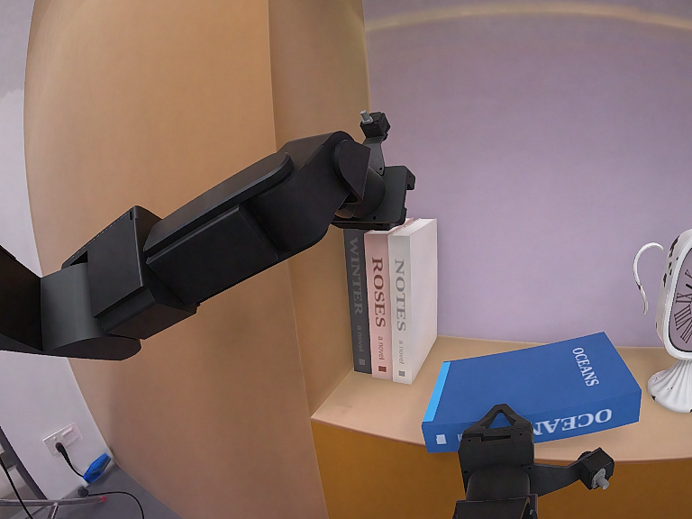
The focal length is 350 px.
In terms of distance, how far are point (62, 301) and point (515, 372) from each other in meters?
0.528

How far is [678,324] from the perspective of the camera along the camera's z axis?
31.0 centimetres

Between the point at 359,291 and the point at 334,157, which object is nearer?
the point at 334,157

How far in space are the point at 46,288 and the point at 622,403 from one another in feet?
2.008

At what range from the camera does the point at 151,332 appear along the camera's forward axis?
309 mm

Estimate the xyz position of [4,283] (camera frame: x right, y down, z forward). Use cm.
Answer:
(-31.3, 2.2, 20.7)

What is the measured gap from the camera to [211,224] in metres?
0.256

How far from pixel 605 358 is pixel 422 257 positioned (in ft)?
0.985

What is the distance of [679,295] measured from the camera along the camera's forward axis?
304 millimetres

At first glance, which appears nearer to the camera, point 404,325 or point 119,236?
point 119,236

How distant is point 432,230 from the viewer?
1.873 ft

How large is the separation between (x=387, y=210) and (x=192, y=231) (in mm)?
200

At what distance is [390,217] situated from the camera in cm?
36.0

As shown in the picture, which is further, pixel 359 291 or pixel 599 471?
pixel 359 291

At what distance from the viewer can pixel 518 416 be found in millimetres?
285

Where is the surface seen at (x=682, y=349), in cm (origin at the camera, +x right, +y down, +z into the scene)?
(47.3, 12.6, 31.0)

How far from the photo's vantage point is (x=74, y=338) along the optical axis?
25.7cm
